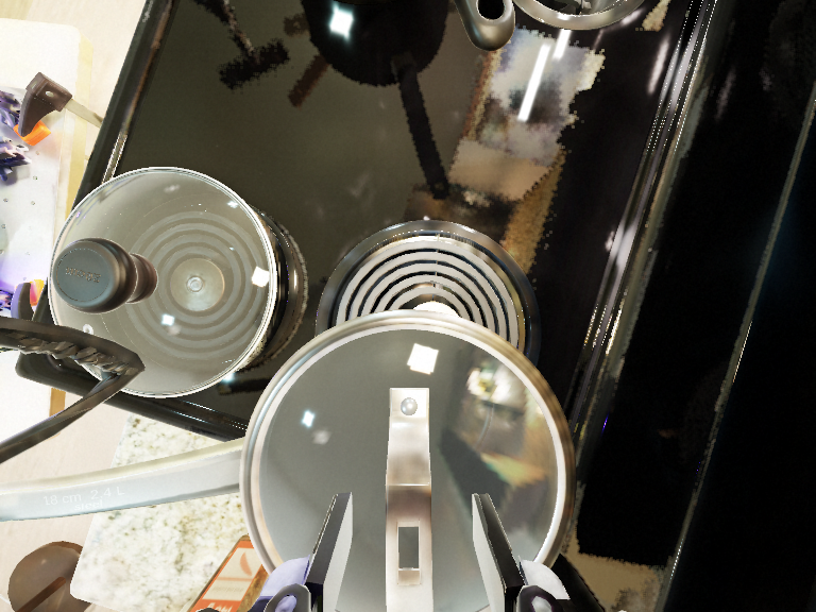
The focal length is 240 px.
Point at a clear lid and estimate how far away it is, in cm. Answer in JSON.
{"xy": [194, 281], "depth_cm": 19.8}
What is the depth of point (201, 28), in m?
0.254
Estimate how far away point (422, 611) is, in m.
0.088
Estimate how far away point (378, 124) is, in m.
0.256
